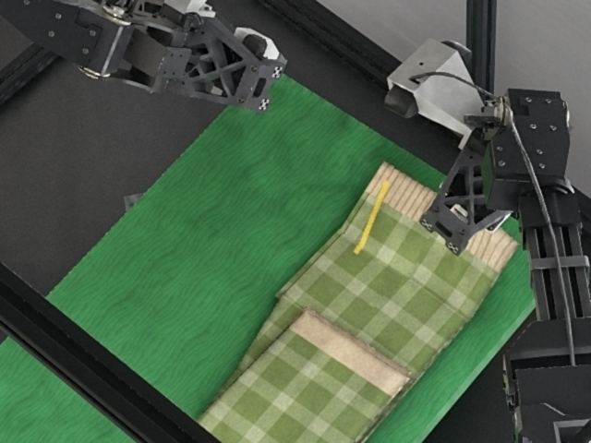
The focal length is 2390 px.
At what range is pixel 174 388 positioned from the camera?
215.0 cm

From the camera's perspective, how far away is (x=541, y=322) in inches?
69.59

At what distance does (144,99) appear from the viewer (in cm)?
241.0

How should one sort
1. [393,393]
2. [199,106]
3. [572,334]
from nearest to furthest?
[572,334] → [393,393] → [199,106]

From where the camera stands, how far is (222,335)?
217.6cm

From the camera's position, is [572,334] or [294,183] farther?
[294,183]

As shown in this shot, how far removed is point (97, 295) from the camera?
220.5 centimetres

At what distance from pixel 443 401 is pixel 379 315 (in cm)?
10.2

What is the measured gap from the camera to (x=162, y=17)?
196.8 cm

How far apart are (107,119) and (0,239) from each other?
0.170m

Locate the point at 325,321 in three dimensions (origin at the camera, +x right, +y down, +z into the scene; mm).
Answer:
(27, 91, 2163)

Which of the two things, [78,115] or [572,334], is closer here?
[572,334]

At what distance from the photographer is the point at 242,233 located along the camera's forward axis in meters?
2.231

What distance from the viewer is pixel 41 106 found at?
7.913 ft

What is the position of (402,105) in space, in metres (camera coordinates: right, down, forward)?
(0.090, -0.098, 2.015)

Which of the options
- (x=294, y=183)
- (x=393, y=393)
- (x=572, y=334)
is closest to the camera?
(x=572, y=334)

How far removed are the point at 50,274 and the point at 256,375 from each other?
0.923ft

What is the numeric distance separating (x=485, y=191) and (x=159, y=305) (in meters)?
0.421

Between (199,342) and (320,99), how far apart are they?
0.287 meters

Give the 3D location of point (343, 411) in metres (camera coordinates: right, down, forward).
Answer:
(0.042, 0.167, 2.109)

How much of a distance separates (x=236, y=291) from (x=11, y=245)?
260mm

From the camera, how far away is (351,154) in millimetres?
2271

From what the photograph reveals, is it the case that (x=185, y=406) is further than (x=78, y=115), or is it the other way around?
(x=78, y=115)
